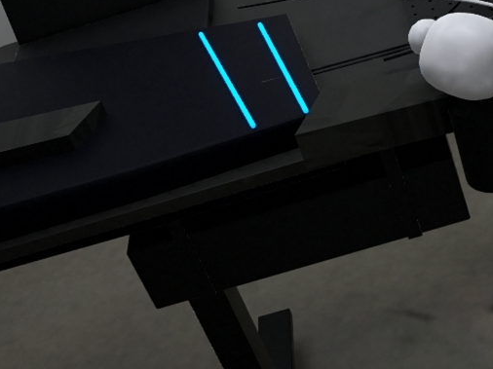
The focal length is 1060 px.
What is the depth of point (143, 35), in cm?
166.3
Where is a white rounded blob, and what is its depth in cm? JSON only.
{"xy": [456, 60], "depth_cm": 111.2}
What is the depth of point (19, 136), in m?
1.395
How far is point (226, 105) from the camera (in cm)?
136.5
